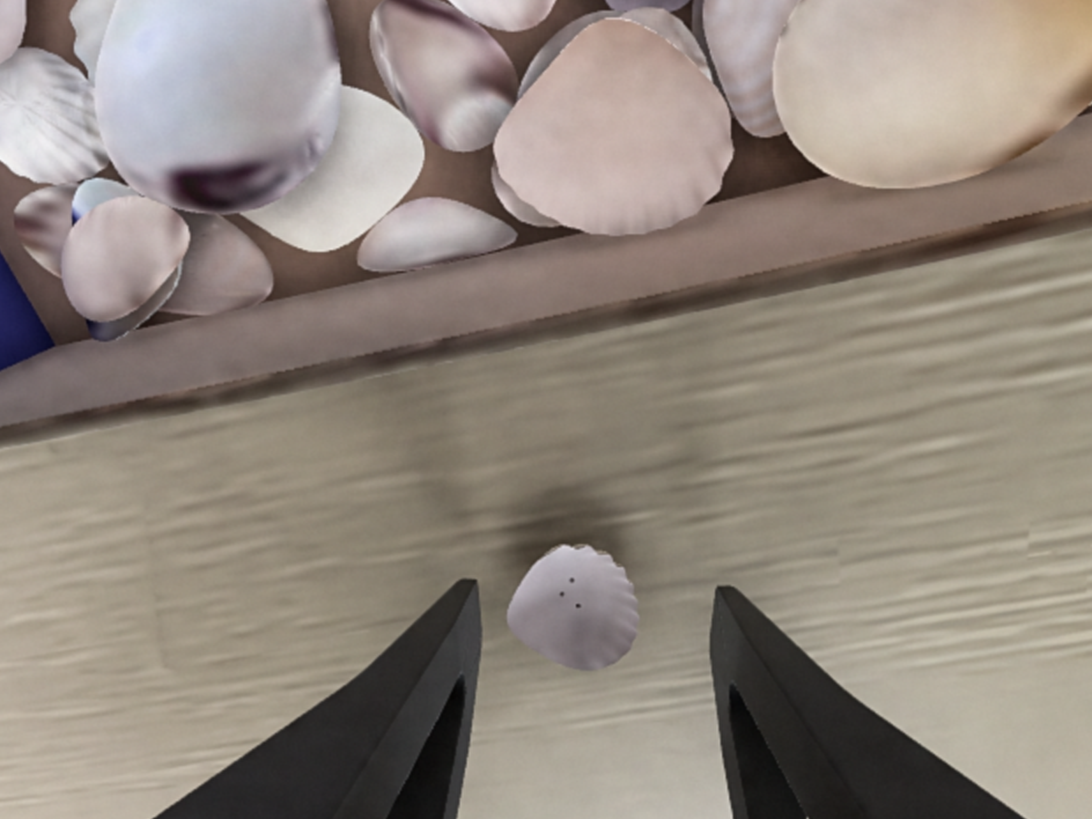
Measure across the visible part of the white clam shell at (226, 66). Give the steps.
Actual span ≈ 2.8 cm
Opposite edges: (97, 66), (339, 66)
Span in pixels = 339 − 97 = 242 px
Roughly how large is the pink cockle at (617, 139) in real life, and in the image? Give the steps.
Actual span ≈ 2.3 cm
Opposite edges: (542, 74), (699, 210)
Span in pixels = √((699 − 542)² + (210 − 74)²) = 208 px
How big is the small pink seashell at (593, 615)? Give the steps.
Actual span ≈ 2.4 cm
Opposite edges: (526, 575), (633, 639)
Span in pixels = √((633 − 526)² + (639 − 575)²) = 125 px
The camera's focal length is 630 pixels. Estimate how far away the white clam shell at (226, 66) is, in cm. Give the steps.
Distance = focal length × actual span ÷ span in pixels = 630 × 2.8 ÷ 242 = 7.3 cm
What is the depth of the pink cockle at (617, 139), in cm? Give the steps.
Distance = focal length × actual span ÷ span in pixels = 630 × 2.3 ÷ 208 = 7.0 cm
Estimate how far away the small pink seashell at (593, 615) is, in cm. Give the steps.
Distance = focal length × actual span ÷ span in pixels = 630 × 2.4 ÷ 125 = 12.1 cm
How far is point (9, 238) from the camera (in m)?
0.092
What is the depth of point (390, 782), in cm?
6.4
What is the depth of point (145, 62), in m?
0.073
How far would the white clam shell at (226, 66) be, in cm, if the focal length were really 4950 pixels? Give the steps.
Distance = focal length × actual span ÷ span in pixels = 4950 × 2.8 ÷ 242 = 57.3 cm
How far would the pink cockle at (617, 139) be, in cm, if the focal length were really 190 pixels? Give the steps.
Distance = focal length × actual span ÷ span in pixels = 190 × 2.3 ÷ 208 = 2.1 cm
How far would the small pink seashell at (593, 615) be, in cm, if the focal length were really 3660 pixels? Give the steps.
Distance = focal length × actual span ÷ span in pixels = 3660 × 2.4 ÷ 125 = 70.3 cm
